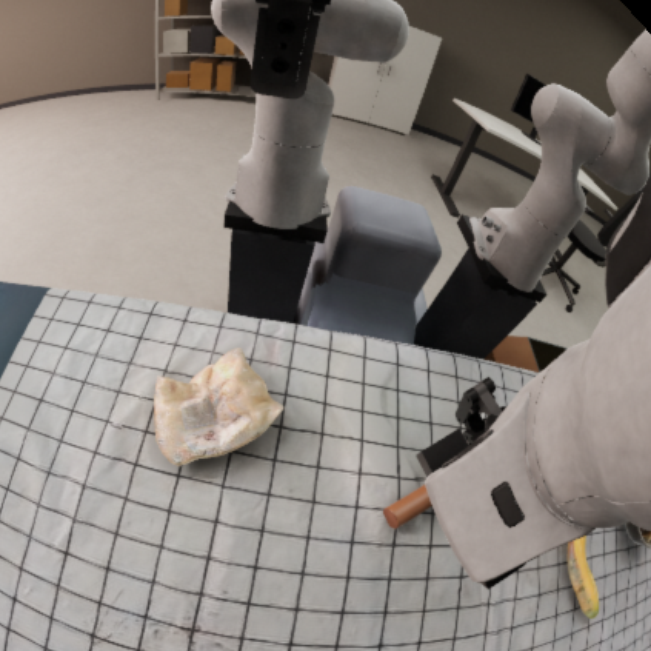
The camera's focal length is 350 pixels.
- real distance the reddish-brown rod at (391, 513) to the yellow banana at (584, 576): 344 mm
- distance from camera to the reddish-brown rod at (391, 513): 315 mm
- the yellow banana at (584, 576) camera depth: 305 mm
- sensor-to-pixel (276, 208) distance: 523 mm
